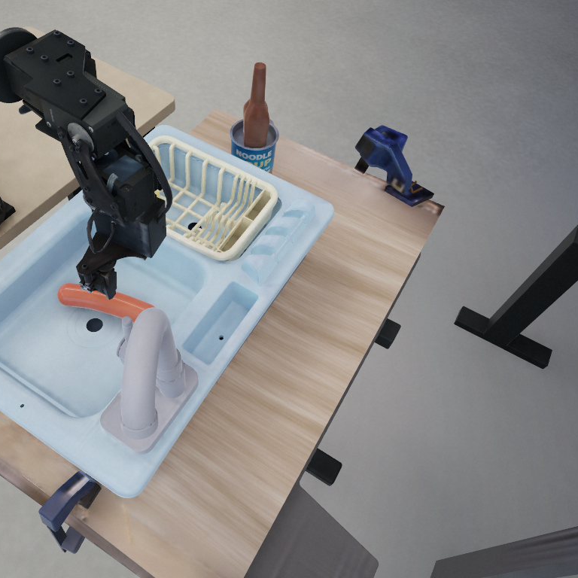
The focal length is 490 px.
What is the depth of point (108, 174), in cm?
33.2
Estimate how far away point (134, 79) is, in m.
0.890
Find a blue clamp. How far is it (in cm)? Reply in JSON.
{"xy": [62, 501], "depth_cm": 42.6}
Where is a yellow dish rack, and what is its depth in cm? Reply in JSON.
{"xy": [232, 251], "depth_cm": 53.0}
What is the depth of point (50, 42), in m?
0.323
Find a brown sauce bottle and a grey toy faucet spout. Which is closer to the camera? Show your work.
Brown sauce bottle: pixel (254, 132), depth: about 63.5 cm
Grey toy faucet spout: pixel (143, 362), depth: about 28.8 cm
Depths: 28.8 < 63.5
Closer to the camera: grey toy faucet spout
